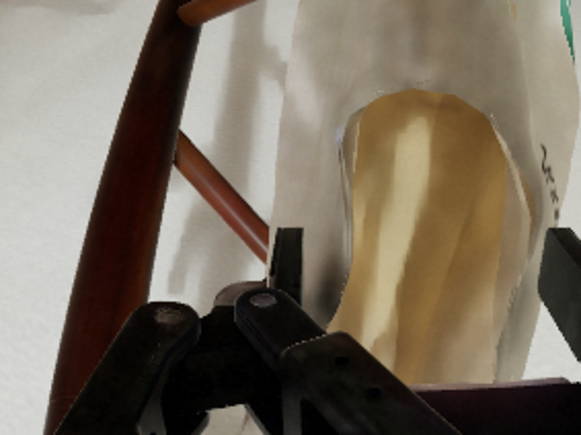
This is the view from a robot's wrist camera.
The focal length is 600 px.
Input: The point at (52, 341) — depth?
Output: Its depth is about 578 mm.
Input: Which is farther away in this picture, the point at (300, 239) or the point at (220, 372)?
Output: It's the point at (300, 239).
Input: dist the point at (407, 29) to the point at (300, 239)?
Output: It comes to 75 mm.
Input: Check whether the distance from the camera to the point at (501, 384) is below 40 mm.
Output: no
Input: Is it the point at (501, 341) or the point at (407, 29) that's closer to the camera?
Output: The nearer one is the point at (407, 29).
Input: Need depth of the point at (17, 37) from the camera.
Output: I'd estimate 944 mm.
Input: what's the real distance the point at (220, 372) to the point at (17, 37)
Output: roughly 1015 mm
